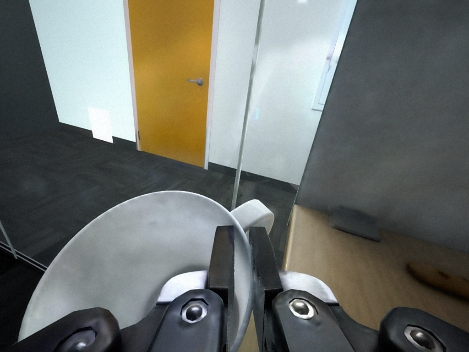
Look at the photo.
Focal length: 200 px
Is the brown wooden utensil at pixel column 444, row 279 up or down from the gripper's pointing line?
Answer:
Down
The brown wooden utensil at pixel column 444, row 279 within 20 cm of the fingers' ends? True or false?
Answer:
False
